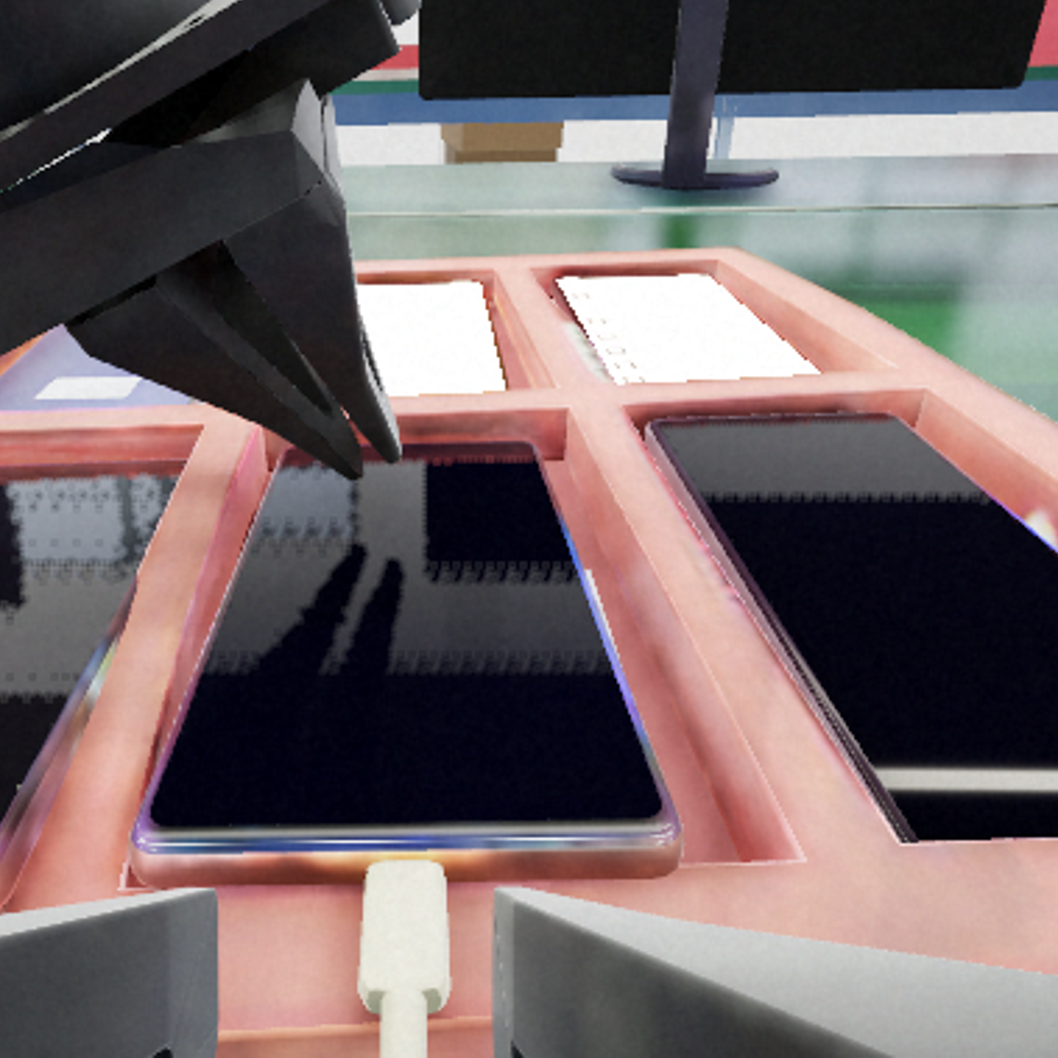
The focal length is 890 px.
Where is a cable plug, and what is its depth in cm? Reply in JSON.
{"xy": [417, 933], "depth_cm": 10.7}
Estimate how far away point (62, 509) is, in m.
0.227
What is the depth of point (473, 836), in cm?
12.0
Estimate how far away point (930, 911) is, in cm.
11.6
